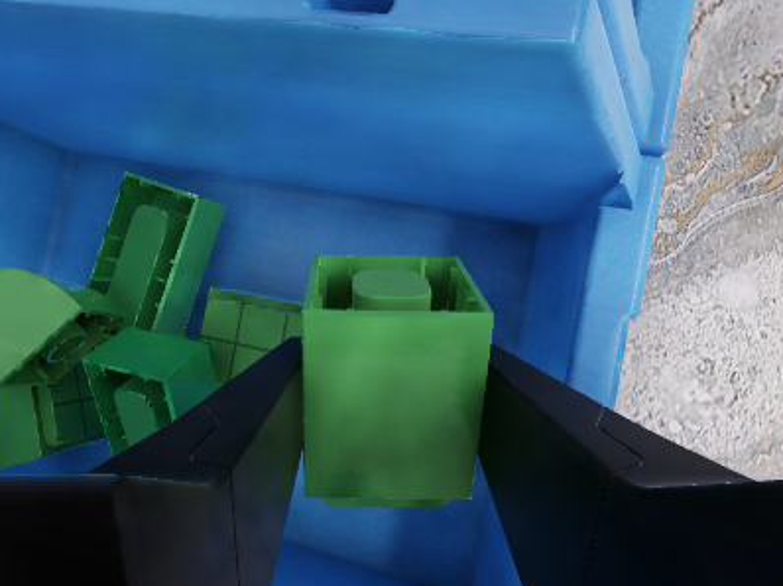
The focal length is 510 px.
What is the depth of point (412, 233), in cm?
18.4
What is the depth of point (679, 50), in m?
0.124
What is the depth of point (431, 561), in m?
0.173
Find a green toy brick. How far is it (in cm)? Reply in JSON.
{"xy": [420, 431], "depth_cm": 9.2}
